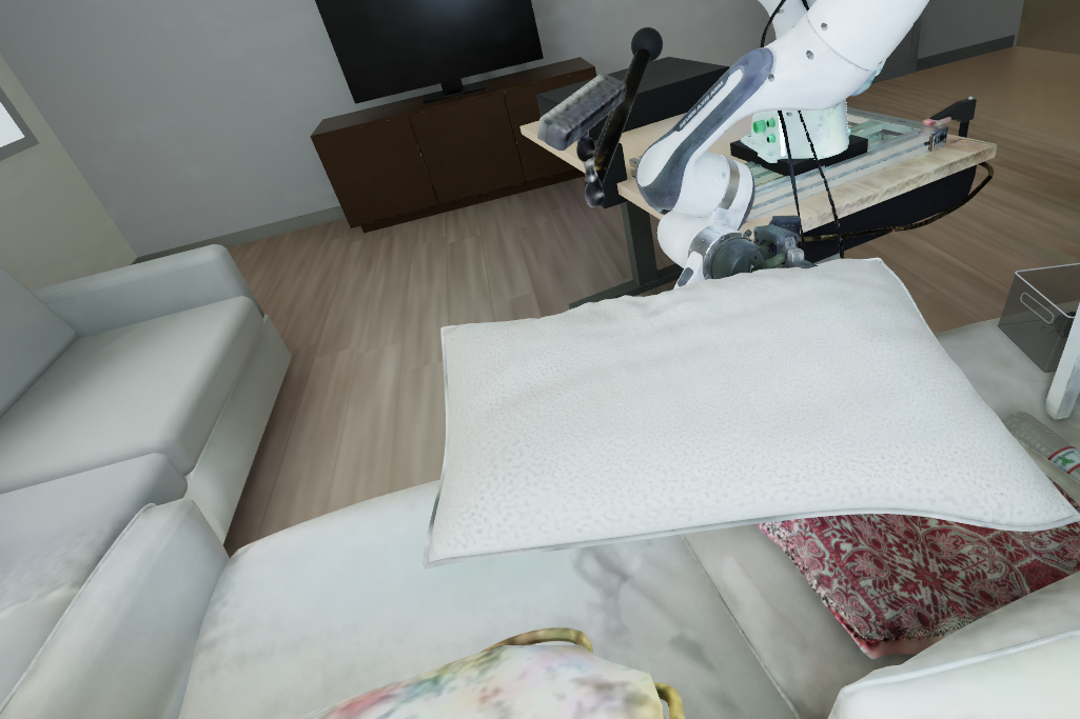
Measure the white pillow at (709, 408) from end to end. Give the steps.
Actual span ≈ 51.1 cm
Endpoints: (445, 425), (977, 392)
Span in pixels = √((977 − 445)² + (425 − 392)²) = 533 px
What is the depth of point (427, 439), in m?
1.932
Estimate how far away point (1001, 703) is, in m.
0.386
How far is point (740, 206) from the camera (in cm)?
90.3
